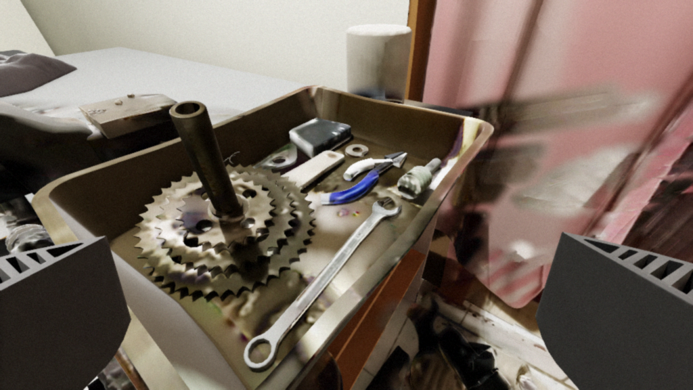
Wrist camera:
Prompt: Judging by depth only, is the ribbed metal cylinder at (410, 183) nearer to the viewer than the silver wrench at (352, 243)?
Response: no

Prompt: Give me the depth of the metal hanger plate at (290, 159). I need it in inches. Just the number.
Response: 15.7

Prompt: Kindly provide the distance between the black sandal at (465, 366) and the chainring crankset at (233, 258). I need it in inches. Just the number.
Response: 34.8

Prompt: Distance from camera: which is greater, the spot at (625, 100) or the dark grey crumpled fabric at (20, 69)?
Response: dark grey crumpled fabric at (20, 69)

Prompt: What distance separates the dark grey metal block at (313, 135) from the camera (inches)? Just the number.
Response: 16.5

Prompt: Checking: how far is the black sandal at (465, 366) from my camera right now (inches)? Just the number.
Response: 32.3

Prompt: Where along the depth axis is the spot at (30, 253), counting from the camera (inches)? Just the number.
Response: 1.9

